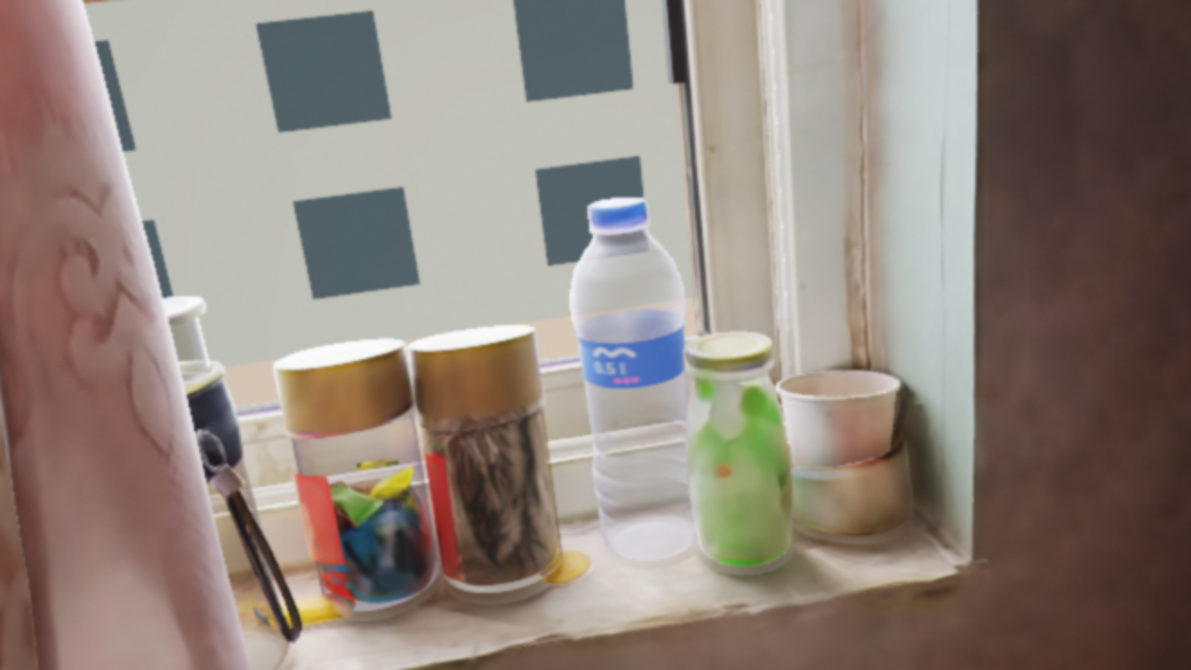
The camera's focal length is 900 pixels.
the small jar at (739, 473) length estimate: 13.4 centimetres
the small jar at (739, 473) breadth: 5.8 centimetres
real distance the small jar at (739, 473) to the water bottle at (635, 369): 8.2 centimetres
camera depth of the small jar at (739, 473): 50.2 centimetres
